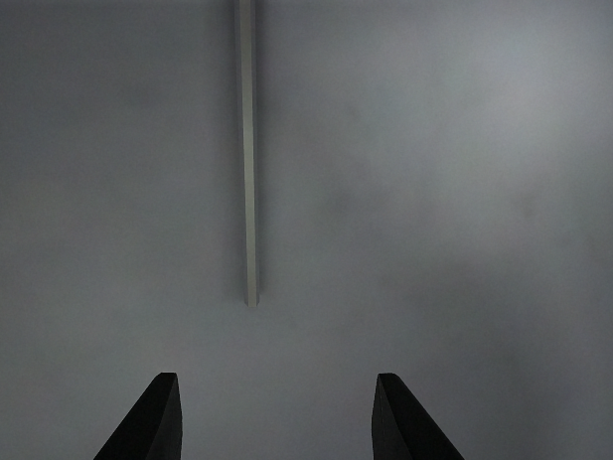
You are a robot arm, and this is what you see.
(1) Check whether the spot at pixel (251, 128) sits less than 0.041 m away from the jaw tips.
Solution: no
(2) What's the along-axis gap between the gripper tips and the spot at pixel (241, 70)?
Solution: 0.082 m
(3) How much lateral travel brings the tool tip in line with the spot at pixel (241, 70)?
Solution: 0.008 m left
(4) What's the approach-axis offset to the spot at pixel (242, 239) from the fingertips?
Solution: 0.083 m
(5) hand lined up w/ the spot at pixel (242, 239) to within 0.014 m?
Solution: no
